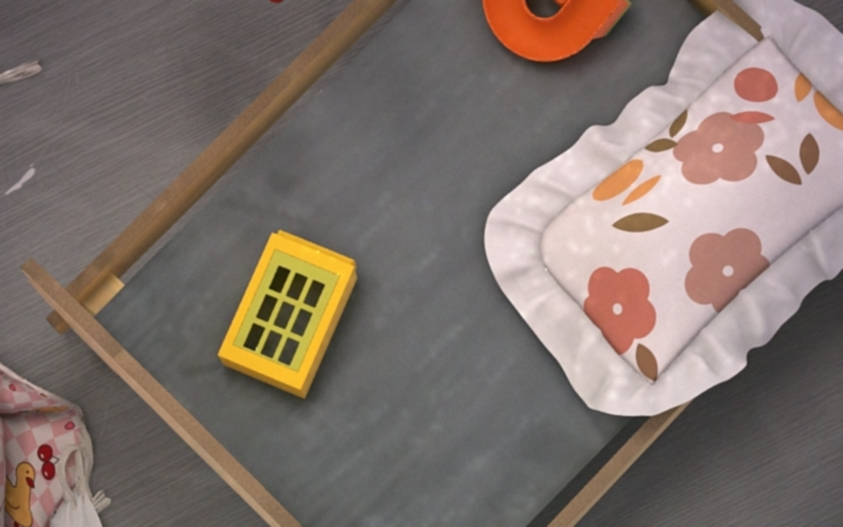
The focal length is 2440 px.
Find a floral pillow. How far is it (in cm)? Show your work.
Location: (672, 293)
Edge pixels: (620, 113), (795, 311)
Size in the image = √((795 - 620)² + (311 - 113)²) = 264 px
Actual size ≈ 19.2 cm
Depth = focal length · actual size / size in the image = 2440 · 19.2 / 264 = 177.5 cm
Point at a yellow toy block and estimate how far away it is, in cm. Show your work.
Location: (334, 271)
Edge pixels: (260, 379), (318, 245)
Size in the image = √((318 - 260)² + (379 - 245)²) = 146 px
Actual size ≈ 10.3 cm
Depth = focal length · actual size / size in the image = 2440 · 10.3 / 146 = 172.1 cm
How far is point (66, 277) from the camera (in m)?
1.83
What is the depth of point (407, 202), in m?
1.76
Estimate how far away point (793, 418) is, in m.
1.79
